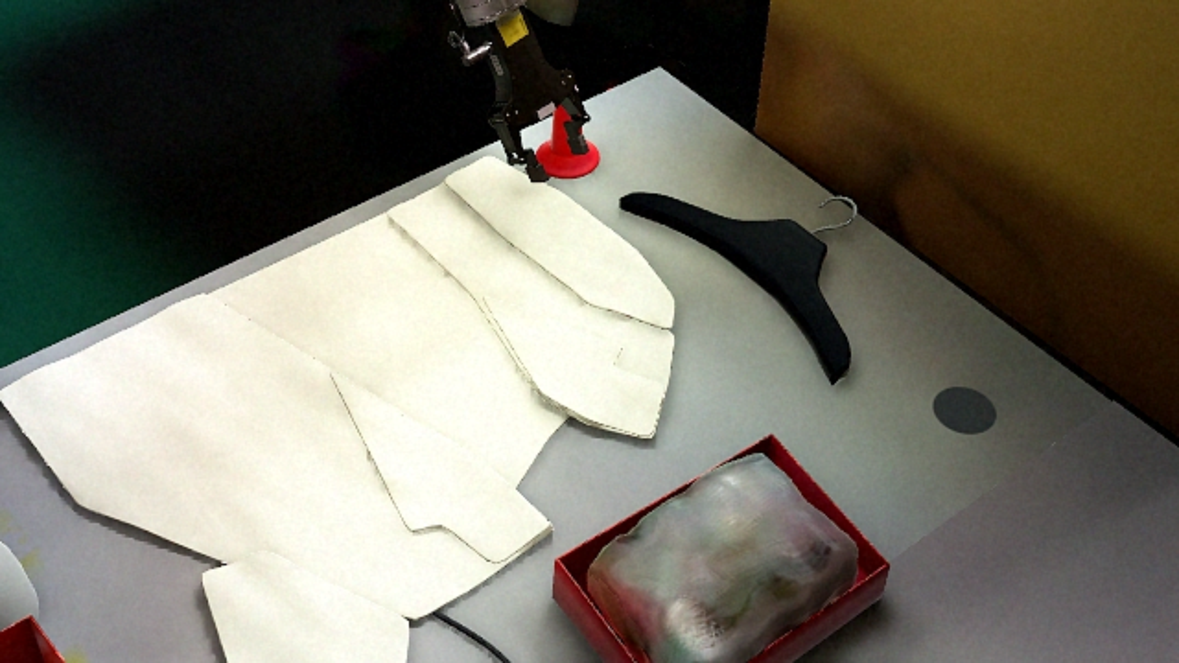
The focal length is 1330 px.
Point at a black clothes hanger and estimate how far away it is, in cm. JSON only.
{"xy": [780, 266], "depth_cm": 125.5}
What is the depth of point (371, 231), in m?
1.302
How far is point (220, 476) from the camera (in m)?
1.083
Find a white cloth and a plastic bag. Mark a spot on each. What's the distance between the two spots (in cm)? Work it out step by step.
White cloth: pixel (387, 511), depth ≈ 106.1 cm
Plastic bag: pixel (691, 603), depth ≈ 93.3 cm
Difference across the image ≈ 23.8 cm
Depth difference = 106.1 − 93.3 = 12.8 cm
Straight-line distance = √(difference across the image² + depth difference²) = √(23.8² + 12.8²) = 27.0 cm
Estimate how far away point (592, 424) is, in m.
1.124
